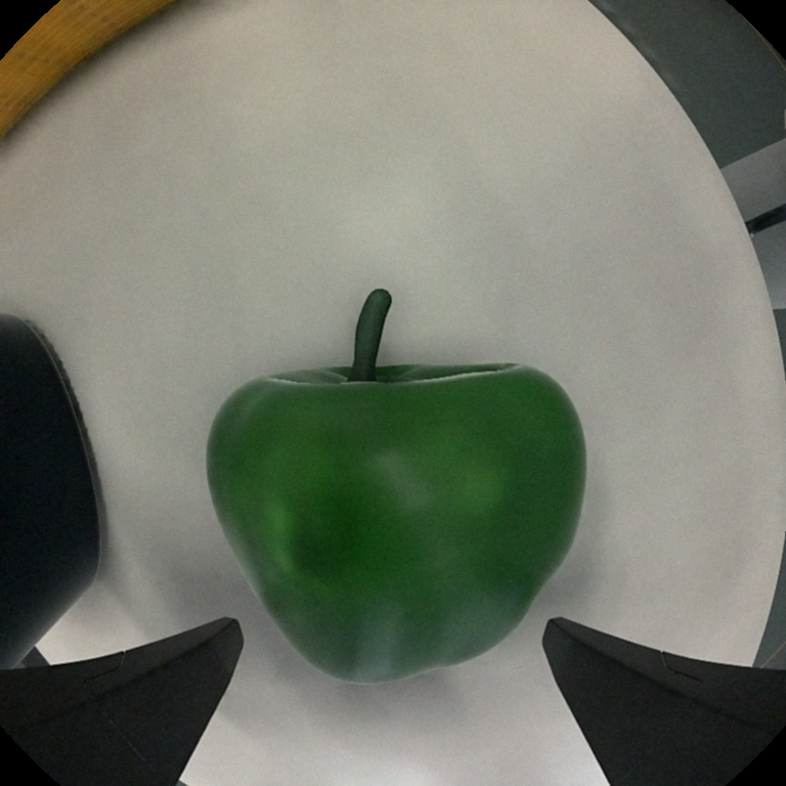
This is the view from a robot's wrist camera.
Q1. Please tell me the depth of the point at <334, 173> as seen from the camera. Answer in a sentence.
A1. The point at <334, 173> lies at roughly 99 mm from the camera.

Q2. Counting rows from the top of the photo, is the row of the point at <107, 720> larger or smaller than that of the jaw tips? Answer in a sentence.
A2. The row number is larger for the point at <107, 720>.

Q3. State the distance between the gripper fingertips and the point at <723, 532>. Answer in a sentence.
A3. Right now, the point at <723, 532> is 169 mm from the gripper tips.

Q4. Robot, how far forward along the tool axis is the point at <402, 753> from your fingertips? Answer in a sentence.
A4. Along where the gripper points, the separation between its tips and the point at <402, 753> is 40 mm.

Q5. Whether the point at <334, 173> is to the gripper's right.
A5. no

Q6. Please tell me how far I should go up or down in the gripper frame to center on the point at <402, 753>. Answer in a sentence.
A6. The up/down move of the end effector in its own frame that lines it up with the point at <402, 753> is 155 mm down.

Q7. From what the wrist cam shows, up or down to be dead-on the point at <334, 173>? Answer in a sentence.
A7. Aiming the end effector at the point at <334, 173> requires, in the camera image, a move up.

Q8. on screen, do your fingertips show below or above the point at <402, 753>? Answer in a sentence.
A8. The fingertips appear above the point at <402, 753> in the picture.

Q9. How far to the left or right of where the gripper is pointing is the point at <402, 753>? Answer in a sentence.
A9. Relative to the jaws, the side-to-side position of the point at <402, 753> is 6 mm to the right.

